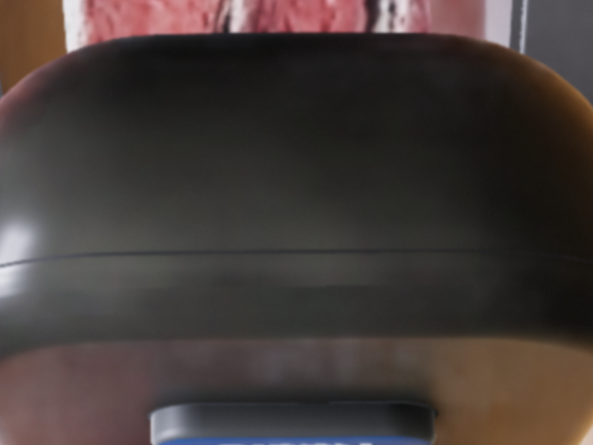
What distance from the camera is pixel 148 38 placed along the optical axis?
9.9 cm

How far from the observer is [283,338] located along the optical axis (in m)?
0.093

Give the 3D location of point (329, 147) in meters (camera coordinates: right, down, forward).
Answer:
(0.002, -0.004, 0.092)

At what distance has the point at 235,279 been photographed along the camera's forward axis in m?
0.090

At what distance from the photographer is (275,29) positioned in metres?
0.757

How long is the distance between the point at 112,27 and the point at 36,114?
658 millimetres

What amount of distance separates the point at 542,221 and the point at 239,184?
0.016 meters

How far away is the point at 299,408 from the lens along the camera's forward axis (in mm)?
106

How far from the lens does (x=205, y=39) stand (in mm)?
98

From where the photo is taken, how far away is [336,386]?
0.335 ft

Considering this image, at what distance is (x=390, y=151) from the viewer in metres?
0.092

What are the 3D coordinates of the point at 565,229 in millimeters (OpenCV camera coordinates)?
(14, 0, 92)

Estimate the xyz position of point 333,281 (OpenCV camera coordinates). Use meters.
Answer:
(0.002, 0.003, 0.090)

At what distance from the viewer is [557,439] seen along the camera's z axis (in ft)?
0.385
